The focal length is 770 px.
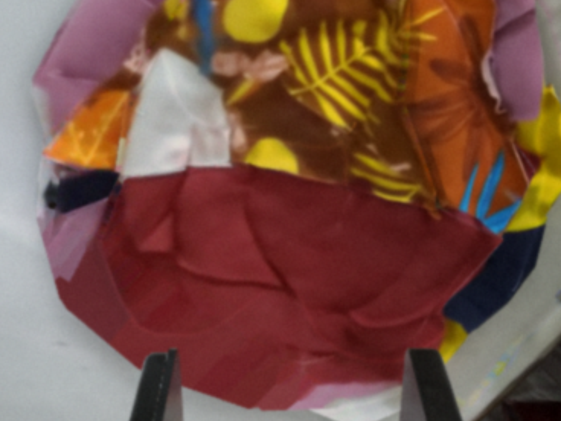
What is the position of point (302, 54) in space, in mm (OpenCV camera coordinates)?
(8, -54, 269)

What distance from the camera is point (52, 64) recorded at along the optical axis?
0.278m

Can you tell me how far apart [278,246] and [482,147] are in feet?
0.285

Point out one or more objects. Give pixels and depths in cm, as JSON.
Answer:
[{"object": "colourful crumpled sheet", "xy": [197, 87], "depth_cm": 27.4}]

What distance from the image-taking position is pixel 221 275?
0.312m

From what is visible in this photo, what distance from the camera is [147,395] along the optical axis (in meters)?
0.130

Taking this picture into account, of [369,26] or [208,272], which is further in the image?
[208,272]

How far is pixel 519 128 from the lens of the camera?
29.0cm

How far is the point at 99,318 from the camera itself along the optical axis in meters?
0.323

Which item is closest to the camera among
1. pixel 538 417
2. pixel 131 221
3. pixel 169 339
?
pixel 131 221

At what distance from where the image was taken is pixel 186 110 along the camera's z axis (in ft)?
0.920

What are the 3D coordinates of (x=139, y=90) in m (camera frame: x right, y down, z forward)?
(-0.051, -0.043, 0.281)

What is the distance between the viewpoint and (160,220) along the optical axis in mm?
296

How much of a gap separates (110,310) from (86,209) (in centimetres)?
4.9

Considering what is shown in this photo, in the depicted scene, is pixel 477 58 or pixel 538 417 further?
pixel 538 417

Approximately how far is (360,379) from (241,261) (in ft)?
0.262

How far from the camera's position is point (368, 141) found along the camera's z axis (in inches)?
11.29

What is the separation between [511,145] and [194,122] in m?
0.119
